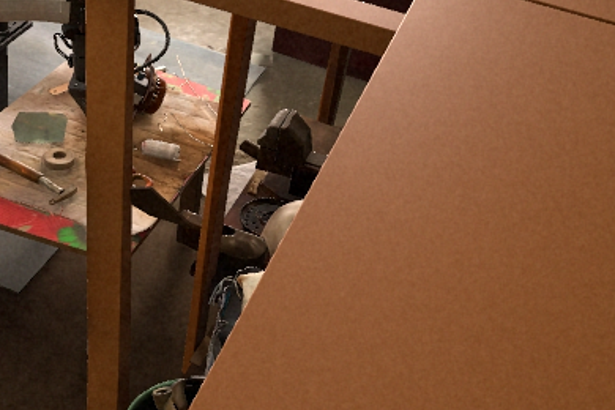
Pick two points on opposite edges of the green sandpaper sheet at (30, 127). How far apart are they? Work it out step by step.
Actual size ≈ 10.7 cm
Edges: (11, 127), (65, 127)
Size in the image = 65 - 11 = 54 px
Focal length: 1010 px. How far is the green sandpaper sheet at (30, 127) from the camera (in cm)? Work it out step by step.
Distance = focal length * actual size / size in the image = 1010 * 10.7 / 54 = 200.1 cm
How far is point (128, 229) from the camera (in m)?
1.633
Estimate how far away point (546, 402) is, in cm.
75.0
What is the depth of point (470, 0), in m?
1.327
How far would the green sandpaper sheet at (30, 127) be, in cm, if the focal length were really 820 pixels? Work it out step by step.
Distance = focal length * actual size / size in the image = 820 * 10.7 / 54 = 162.5 cm
